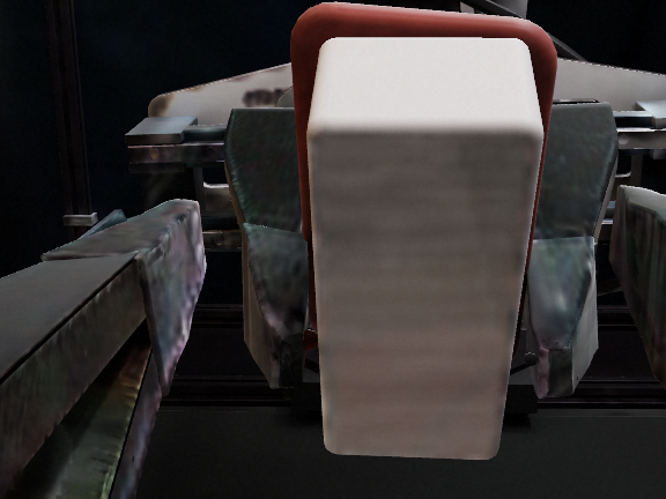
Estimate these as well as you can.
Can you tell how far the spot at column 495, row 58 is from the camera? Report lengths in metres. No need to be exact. ~0.13 m.
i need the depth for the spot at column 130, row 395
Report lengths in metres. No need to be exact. ~0.12 m.
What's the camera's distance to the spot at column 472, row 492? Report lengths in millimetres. ~622 mm.
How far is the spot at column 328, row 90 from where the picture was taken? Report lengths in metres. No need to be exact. ~0.13 m.
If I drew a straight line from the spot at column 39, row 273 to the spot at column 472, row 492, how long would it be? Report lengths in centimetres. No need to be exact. ~55 cm.
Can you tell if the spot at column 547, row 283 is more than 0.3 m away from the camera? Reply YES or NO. NO.
